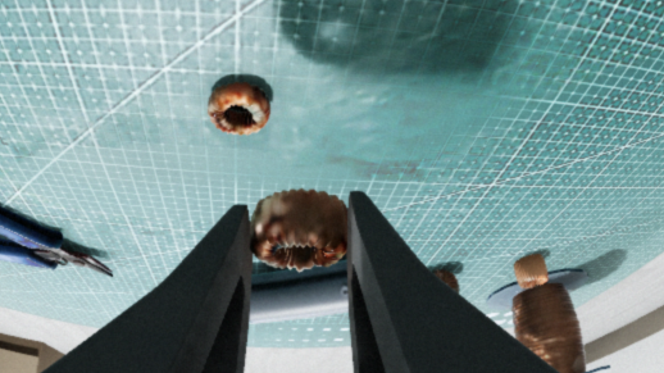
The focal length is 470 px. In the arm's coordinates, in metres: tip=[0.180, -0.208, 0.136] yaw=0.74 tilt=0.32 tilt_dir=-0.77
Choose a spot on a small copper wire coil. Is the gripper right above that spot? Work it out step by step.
Small copper wire coil: at (244, 124)
Where the gripper would land: (298, 73)
Error right in the picture ≈ -0.017 m
Error up in the picture ≈ -0.014 m
Picture right, in the arm's axes = (cos(yaw), sin(yaw)) = (cos(0.74), sin(0.74)) = (0.738, 0.674)
Picture up, in the arm's axes = (-sin(yaw), cos(yaw)) = (-0.674, 0.738)
Move = error right × picture right + error up × picture up = -0.017 × (0.738, 0.674) + (-0.014) × (-0.674, 0.738) = (-0.003, -0.022) m
Goal = tip + move = (0.180, -0.208) + (-0.003, -0.022) = (0.177, -0.230) m
Length of the move = √((-0.003)² + (-0.022)²) = 0.022 m
Lined up (within 0.02 m)? 0.022 ≥ 0.02, so no
